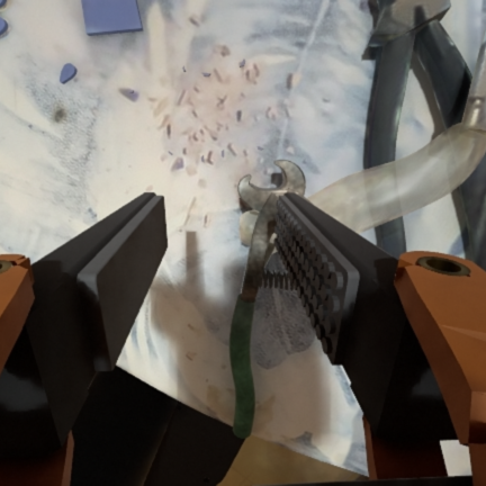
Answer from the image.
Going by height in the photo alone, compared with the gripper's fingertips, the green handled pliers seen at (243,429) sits lower.
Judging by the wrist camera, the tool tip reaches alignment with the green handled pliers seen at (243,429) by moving down.
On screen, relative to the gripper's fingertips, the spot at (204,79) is higher.
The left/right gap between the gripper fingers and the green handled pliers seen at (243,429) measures 0.5 inches right.
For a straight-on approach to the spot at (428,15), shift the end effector 4.3 inches right and 3.4 inches up.
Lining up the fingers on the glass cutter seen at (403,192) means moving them 3.7 inches right and 0.1 inches up.
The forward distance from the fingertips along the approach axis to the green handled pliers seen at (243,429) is 1.2 inches.
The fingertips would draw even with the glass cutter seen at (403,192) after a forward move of 1.6 inches.
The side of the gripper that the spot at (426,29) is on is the right.
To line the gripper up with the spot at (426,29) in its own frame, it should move 4.4 inches right and 3.2 inches up.
